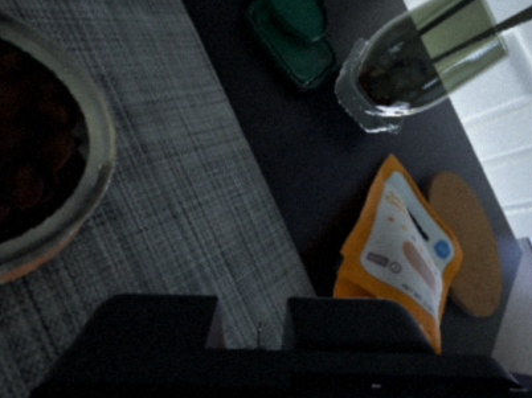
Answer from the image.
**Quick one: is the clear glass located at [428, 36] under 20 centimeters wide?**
Yes

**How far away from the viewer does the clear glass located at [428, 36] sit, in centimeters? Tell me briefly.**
That's 23.2 centimeters.

